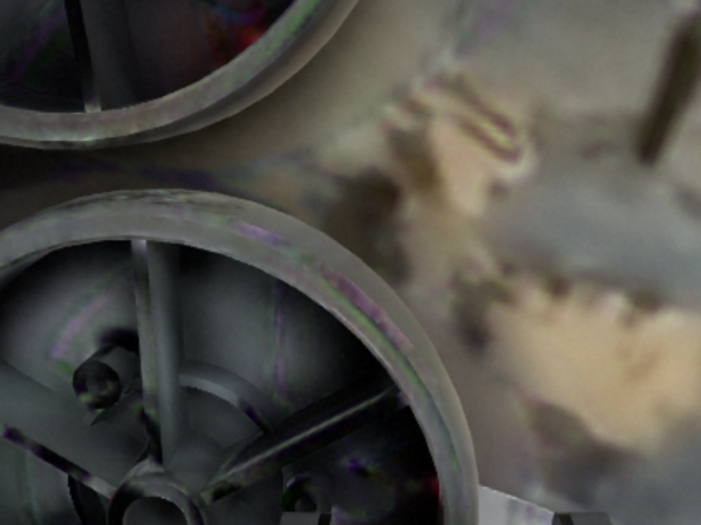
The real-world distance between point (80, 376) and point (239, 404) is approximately 0.028 m.
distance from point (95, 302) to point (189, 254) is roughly 0.020 m
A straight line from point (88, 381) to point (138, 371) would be 0.009 m long.
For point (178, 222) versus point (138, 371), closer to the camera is point (178, 222).
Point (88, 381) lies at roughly 0.169 m from the camera.
